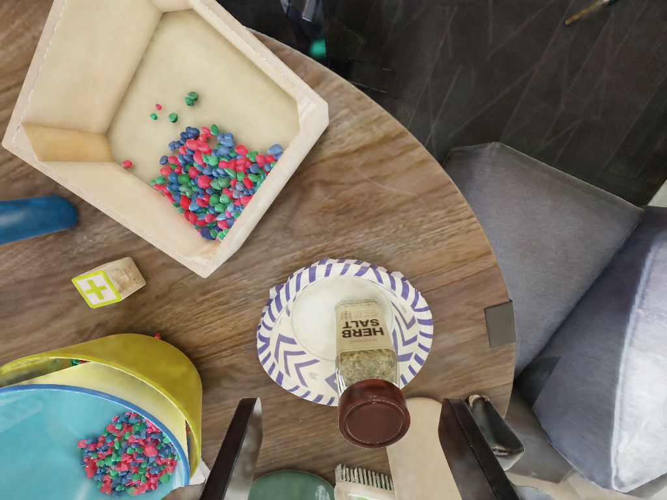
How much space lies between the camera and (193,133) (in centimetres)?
18.5

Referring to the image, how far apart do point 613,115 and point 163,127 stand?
1.730m

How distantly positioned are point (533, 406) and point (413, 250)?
1278mm

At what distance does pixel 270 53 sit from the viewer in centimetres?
12.8

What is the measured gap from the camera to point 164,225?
0.577 ft

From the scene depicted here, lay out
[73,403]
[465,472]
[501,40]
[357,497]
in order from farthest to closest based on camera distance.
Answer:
[501,40] > [357,497] > [73,403] > [465,472]

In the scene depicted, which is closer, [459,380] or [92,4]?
[92,4]

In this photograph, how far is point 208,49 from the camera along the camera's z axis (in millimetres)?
173

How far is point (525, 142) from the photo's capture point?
1148mm

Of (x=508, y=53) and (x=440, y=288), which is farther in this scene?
(x=508, y=53)

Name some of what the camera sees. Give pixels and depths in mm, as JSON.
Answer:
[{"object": "wooden toy block", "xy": [111, 276], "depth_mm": 207}, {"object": "glass jar", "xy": [361, 327], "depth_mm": 198}, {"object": "blue block", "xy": [23, 212], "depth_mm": 180}, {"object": "wooden box", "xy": [172, 56], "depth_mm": 174}, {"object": "gravel", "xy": [139, 465], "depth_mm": 237}]

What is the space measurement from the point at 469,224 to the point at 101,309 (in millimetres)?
358

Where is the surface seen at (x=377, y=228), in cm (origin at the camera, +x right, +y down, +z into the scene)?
(3.9, -1.9, 22.2)

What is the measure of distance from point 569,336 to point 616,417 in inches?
10.49

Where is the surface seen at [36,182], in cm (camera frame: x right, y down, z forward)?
(-24.6, -5.6, 20.8)

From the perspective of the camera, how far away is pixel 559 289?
3.215ft

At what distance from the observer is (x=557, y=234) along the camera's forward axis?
2.992 ft

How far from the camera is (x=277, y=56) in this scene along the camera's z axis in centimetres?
18.1
